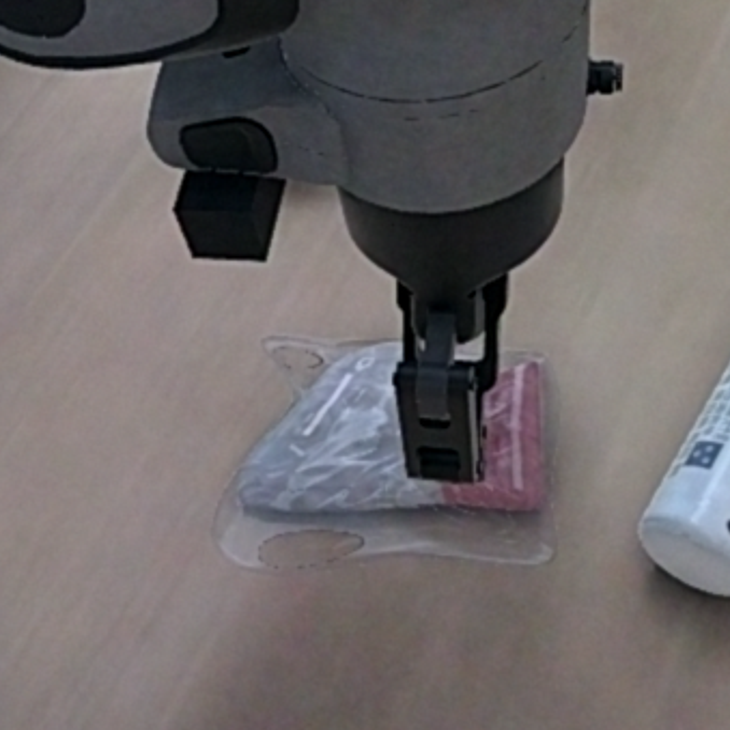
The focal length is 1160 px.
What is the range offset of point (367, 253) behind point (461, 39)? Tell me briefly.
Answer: 0.099 meters behind.
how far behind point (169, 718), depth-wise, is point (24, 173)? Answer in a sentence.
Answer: Depth difference is 0.182 meters.
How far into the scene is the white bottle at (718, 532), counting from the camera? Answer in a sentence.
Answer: It's 0.462 meters away.
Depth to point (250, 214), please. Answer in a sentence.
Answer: The camera is 0.346 meters from point (250, 214).
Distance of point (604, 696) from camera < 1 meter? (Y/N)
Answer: Y
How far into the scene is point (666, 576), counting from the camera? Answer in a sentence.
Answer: It's about 0.508 meters away.
